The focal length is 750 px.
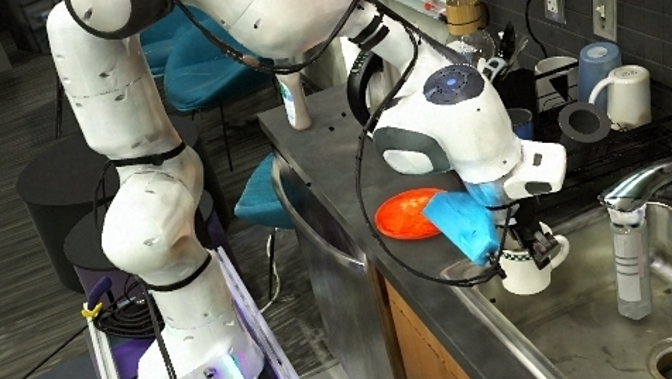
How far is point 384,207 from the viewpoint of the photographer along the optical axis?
1.424 m

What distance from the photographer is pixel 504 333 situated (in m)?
1.061

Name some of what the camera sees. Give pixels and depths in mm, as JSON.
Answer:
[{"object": "clear dish soap bottle", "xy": [298, 118], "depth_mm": 1791}, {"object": "black plate rack", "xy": [660, 120], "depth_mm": 1241}, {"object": "faucet", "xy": [628, 194], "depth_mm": 978}]

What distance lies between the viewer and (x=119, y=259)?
0.991 m

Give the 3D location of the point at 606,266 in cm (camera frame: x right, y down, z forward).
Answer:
(47.5, 13.5, 130.3)

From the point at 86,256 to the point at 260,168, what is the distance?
2.179 feet

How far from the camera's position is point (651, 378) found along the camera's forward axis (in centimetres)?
110.5

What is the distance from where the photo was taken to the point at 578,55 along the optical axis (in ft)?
5.250

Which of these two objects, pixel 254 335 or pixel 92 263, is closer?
pixel 254 335

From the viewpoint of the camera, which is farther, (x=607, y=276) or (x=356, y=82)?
(x=356, y=82)

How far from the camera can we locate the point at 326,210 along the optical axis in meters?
1.555

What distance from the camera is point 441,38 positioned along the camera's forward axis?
8.560 feet

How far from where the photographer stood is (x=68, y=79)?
3.138 feet

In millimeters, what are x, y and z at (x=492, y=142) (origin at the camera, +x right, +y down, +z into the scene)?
(184, -56, 886)

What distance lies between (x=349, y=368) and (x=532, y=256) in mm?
1090

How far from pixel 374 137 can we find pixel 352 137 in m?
0.758

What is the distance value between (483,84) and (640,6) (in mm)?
664

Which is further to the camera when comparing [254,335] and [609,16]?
[609,16]
